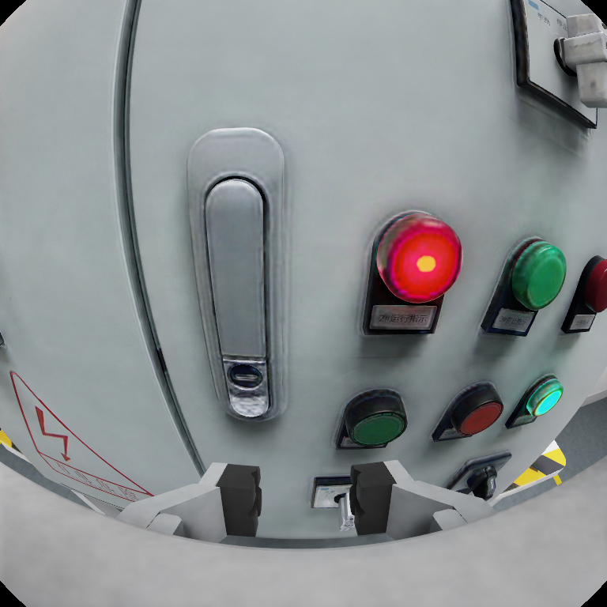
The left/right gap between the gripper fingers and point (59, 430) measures 0.206 meters left.
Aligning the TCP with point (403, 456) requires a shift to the right.
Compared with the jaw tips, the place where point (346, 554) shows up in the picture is lower.
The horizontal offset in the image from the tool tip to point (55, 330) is 0.132 meters left.
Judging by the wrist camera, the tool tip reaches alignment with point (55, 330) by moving up.
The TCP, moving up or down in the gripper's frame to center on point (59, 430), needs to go 0.042 meters down.
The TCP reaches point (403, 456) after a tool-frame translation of 0.065 meters right, 0.034 meters down and 0.081 meters forward.
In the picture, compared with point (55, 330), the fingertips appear lower.
